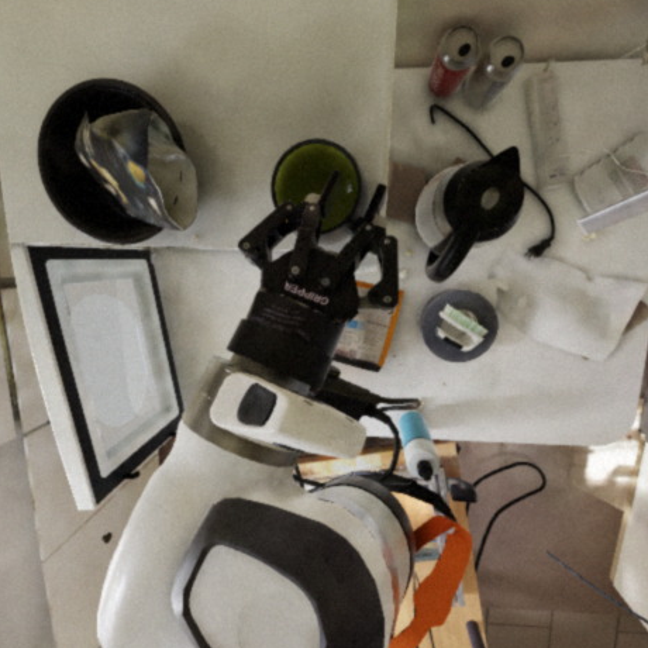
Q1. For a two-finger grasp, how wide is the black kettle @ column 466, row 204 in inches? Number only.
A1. 7.5

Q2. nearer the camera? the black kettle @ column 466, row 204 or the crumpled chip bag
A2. crumpled chip bag

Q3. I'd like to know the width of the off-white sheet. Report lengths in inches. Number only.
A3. 6.7

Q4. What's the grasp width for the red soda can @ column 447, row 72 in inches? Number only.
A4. 2.5

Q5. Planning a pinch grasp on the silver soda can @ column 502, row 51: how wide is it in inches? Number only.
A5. 2.5

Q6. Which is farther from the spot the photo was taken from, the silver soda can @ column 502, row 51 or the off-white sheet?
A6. off-white sheet

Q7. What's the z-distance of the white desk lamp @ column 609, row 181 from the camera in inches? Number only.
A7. 25.9

